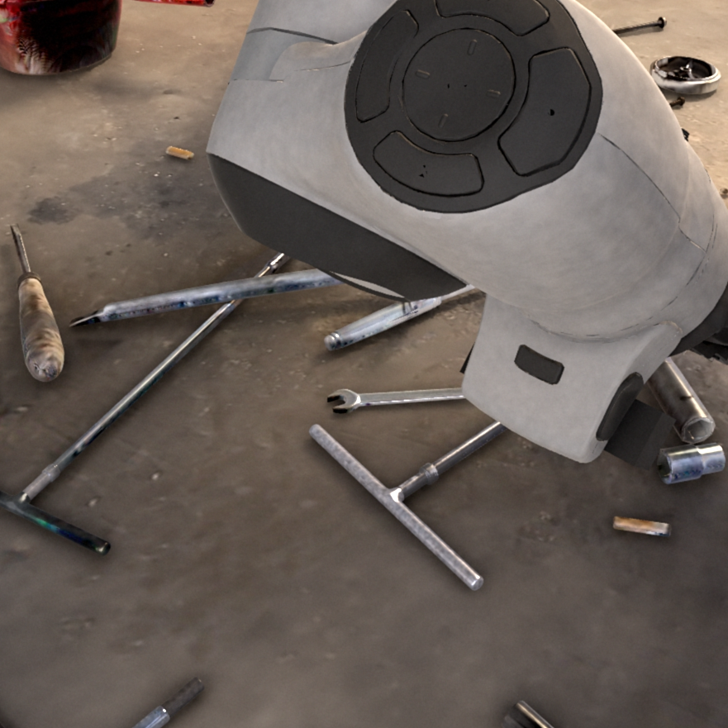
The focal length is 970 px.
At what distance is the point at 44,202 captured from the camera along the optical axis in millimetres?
867

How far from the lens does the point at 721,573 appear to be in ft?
1.757

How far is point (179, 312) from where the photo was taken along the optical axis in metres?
0.735

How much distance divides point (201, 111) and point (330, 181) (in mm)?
735

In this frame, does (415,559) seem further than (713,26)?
No

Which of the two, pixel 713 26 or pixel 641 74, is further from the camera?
pixel 713 26

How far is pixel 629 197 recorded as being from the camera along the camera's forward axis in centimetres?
27.9

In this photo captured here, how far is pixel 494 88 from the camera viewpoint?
0.854ft

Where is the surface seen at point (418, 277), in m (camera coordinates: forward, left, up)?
(0.340, -0.019, 0.030)

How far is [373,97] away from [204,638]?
0.336m

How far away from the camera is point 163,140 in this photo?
954 millimetres

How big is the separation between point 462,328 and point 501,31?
0.456 m

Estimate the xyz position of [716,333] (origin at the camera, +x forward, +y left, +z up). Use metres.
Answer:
(0.442, -0.161, 0.014)

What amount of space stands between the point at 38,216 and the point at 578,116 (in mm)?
684

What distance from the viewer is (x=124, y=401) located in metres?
0.645

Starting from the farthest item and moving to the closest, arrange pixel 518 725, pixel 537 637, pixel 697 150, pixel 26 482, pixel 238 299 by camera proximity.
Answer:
pixel 697 150 > pixel 238 299 > pixel 26 482 > pixel 537 637 > pixel 518 725

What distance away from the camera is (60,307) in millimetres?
743
